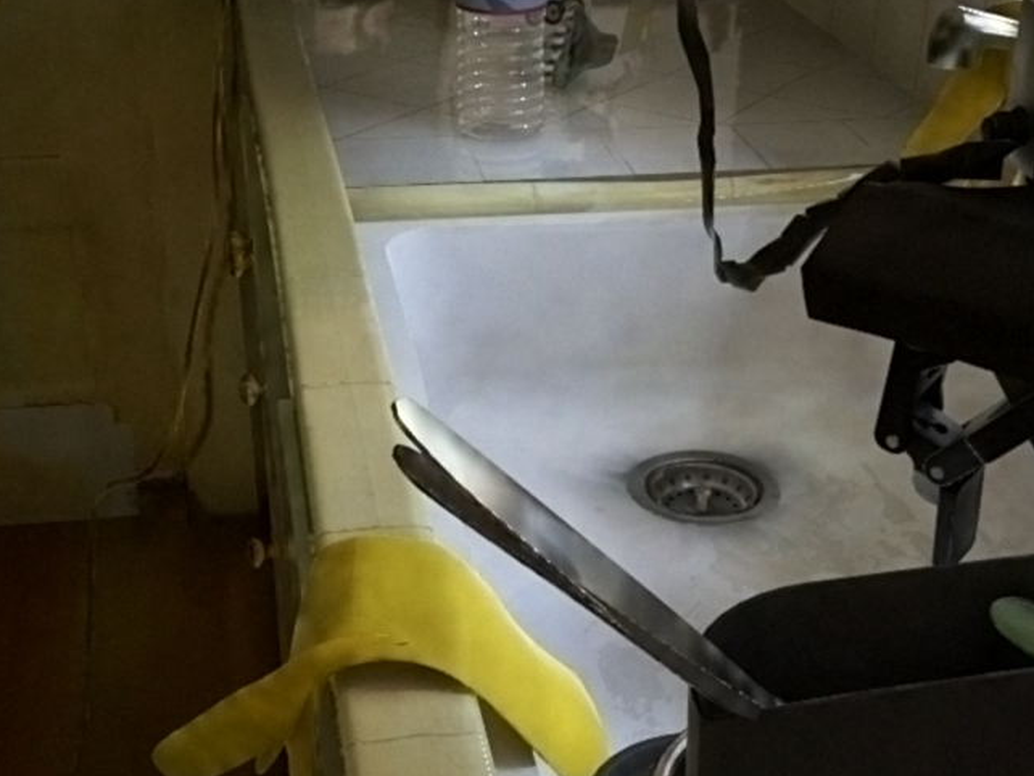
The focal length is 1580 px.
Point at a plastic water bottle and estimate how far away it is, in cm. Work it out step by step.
Location: (485, 34)
Opposite edges: (455, 8), (545, 8)
Size in the image = 545 - 455 = 90 px
Actual size ~ 6.9 cm
Distance from the camera = focal length * actual size / size in the image = 1580 * 6.9 / 90 = 121.1 cm
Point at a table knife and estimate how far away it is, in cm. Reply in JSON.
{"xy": [728, 686], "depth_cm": 36.2}
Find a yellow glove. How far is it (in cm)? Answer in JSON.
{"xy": [443, 620], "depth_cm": 64.6}
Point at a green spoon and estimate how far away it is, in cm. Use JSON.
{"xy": [1028, 617], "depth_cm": 41.8}
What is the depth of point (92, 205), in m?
2.258
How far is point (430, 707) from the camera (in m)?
0.614
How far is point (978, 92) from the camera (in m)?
0.835
